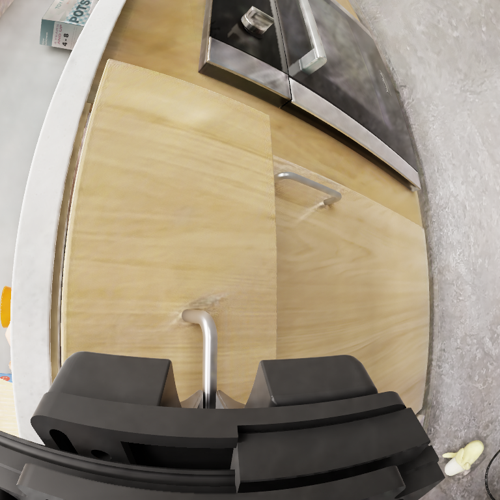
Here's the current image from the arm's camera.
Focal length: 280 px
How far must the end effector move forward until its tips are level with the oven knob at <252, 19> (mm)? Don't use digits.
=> Two hundred seventy-eight millimetres.
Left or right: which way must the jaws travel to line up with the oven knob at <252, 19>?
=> Right.
